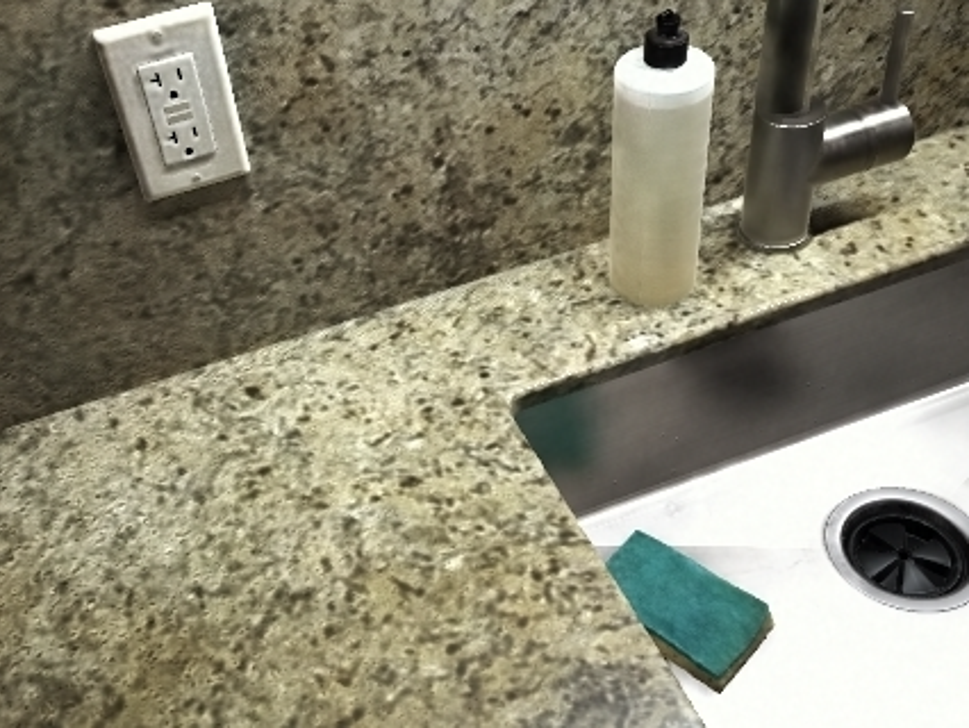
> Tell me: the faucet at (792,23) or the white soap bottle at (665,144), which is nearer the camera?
The faucet
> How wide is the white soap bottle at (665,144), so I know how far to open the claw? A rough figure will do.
Approximately 6 cm
